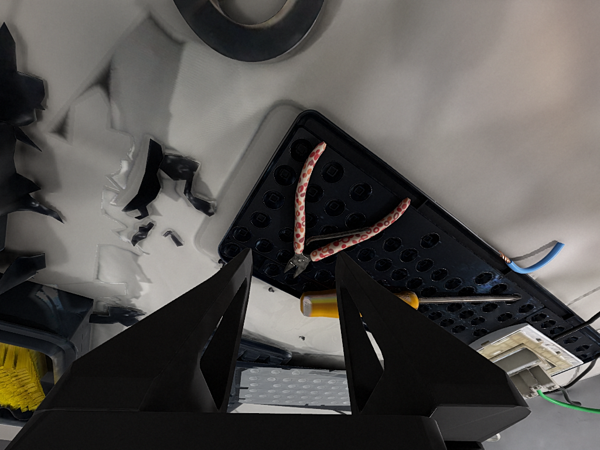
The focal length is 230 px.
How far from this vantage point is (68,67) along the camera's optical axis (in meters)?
0.12

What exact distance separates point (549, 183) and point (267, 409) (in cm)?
49.3

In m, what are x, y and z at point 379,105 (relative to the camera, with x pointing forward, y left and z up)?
(0.133, -0.047, 0.070)

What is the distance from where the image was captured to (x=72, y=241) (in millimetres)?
191

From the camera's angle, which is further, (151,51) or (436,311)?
(436,311)

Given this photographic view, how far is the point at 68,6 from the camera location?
10.9 cm

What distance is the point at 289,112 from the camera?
13.5cm

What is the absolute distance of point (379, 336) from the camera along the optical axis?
0.06m

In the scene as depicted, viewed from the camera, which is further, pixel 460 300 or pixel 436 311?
pixel 436 311

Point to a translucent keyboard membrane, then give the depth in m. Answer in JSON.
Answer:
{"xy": [331, 392], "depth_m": 0.308}

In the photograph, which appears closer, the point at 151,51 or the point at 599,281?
the point at 151,51

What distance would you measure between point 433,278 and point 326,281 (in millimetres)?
93

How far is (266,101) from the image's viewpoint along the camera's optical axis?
132 millimetres

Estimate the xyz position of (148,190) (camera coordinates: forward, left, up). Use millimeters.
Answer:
(158, 105, 24)

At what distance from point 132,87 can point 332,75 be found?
112 millimetres

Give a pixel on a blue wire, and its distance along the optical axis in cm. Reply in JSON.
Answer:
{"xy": [514, 267], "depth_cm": 18.2}

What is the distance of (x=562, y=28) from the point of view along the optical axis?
11.3 cm

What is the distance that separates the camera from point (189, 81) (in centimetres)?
12.6

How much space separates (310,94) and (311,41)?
0.02 metres
